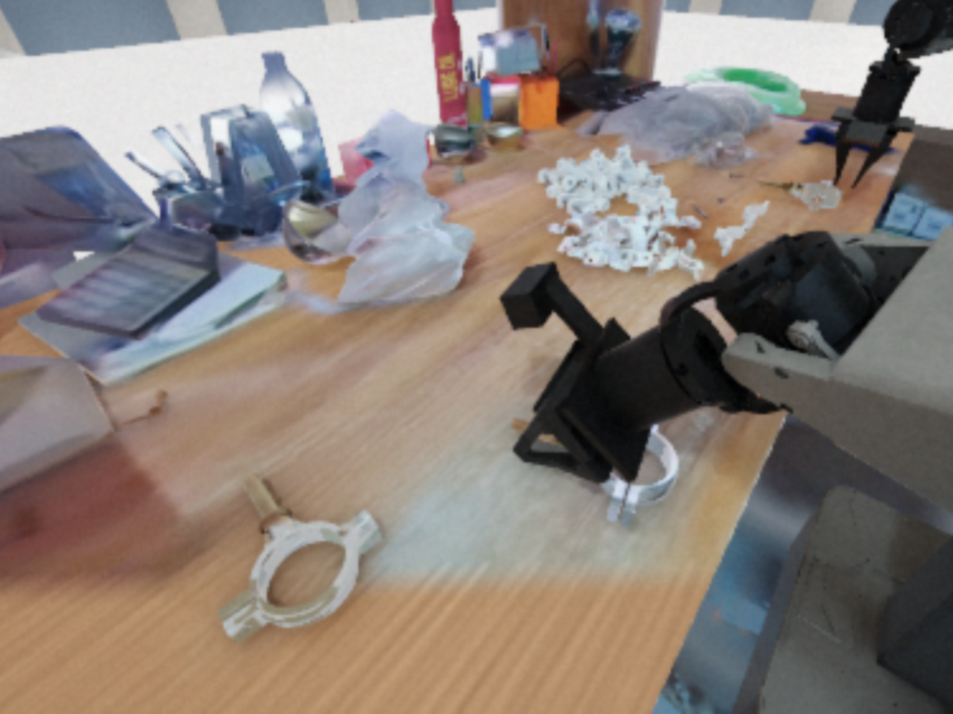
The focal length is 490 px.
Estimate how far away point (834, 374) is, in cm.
19.6
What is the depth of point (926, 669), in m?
0.669
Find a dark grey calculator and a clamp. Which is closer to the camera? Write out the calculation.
Dark grey calculator: at (174, 257), depth: about 54.5 cm
Clamp: at (349, 537), depth: about 31.8 cm
Compare the depths: 31.8 < 54.5
Closer to the camera: clamp
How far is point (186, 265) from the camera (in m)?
0.536
